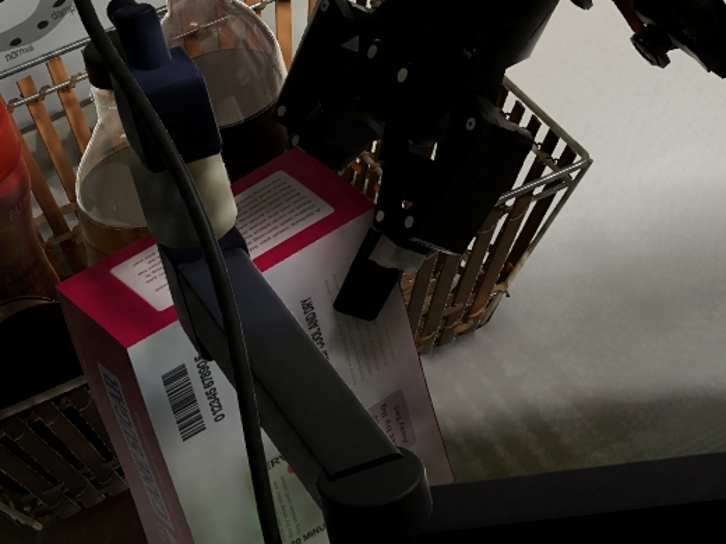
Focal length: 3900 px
Q1. depth from camera for point (x=666, y=78)
[a] 3.07 metres
[b] 1.95 metres
A1. [b]

Q2. From the camera, how far is point (x=50, y=85)?
[a] 1.98 metres
[b] 5.67 metres
[c] 9.61 metres
[d] 3.35 metres
A2. [a]

Q3. Point (x=652, y=102) or point (x=200, y=155): which one is nearer the camera?
[a] point (x=200, y=155)
[b] point (x=652, y=102)
A3. [a]

Q4. Is the separation between point (x=48, y=170) and the camera under 4.8 metres?
[a] No
[b] Yes
A4. [b]

Q5. Give me the depth of point (x=291, y=297).
[a] 2.42 metres
[b] 1.56 metres
[c] 3.75 metres
[d] 5.82 metres
A5. [b]

Q6. What's the distance from my viewpoint to point (x=718, y=108)?
[a] 3.59 metres
[b] 6.70 metres
[c] 1.92 metres
A6. [c]

